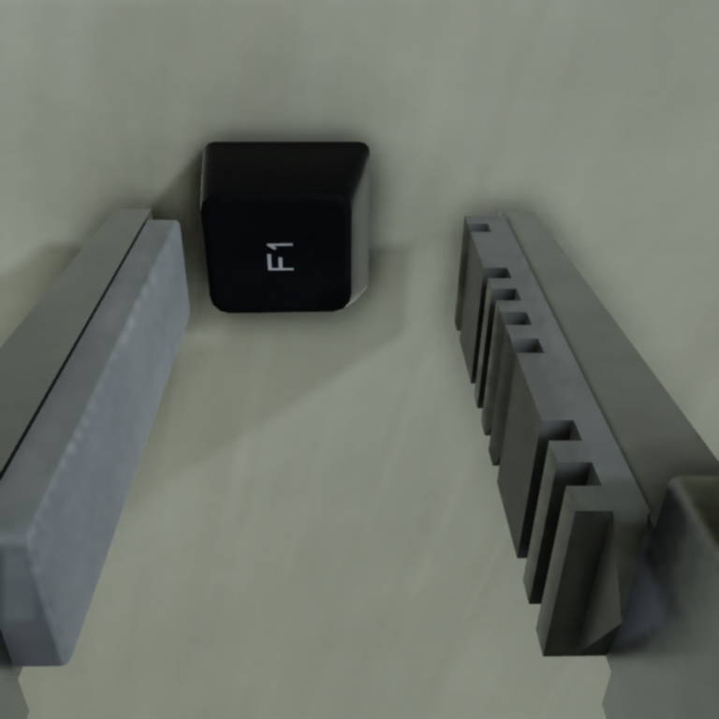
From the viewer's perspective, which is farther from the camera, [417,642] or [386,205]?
[417,642]

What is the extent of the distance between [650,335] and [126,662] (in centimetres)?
10.0

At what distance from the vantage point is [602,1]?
77 mm

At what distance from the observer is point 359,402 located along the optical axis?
0.103m

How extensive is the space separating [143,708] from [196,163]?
10.2 cm

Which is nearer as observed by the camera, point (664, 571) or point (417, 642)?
point (664, 571)

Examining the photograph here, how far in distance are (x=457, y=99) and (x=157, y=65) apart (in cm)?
3.2

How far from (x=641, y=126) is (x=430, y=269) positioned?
28 millimetres

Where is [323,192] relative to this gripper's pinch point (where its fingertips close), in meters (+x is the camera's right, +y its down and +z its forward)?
(0.000, -0.007, -0.003)

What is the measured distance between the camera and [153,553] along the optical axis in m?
0.117

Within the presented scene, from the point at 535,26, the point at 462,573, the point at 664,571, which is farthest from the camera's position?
the point at 462,573

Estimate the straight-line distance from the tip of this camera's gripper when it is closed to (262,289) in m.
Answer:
0.008

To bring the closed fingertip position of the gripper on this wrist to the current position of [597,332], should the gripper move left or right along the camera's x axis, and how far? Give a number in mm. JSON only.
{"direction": "right", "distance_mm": 21}

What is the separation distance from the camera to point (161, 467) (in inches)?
4.25

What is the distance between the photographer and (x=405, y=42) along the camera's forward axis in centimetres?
7.9

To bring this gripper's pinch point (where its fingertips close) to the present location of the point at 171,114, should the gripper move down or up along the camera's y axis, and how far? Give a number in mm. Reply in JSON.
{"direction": "up", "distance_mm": 17}

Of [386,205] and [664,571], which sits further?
[386,205]

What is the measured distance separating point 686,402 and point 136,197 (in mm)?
76

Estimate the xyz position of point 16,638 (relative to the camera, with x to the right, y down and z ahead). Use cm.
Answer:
(-1.9, 1.6, 4.3)

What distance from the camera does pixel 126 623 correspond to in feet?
0.411

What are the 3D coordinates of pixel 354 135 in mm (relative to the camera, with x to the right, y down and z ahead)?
(-1, -25, 84)

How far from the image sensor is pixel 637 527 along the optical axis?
0.040m

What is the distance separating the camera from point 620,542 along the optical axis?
40mm

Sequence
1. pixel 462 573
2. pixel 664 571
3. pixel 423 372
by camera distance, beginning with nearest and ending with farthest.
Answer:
pixel 664 571 → pixel 423 372 → pixel 462 573

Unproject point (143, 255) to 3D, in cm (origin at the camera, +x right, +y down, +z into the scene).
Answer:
(-1.9, -0.9, 6.8)

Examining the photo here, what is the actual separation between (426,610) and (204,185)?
0.081 meters

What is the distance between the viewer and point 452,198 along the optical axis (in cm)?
8.8
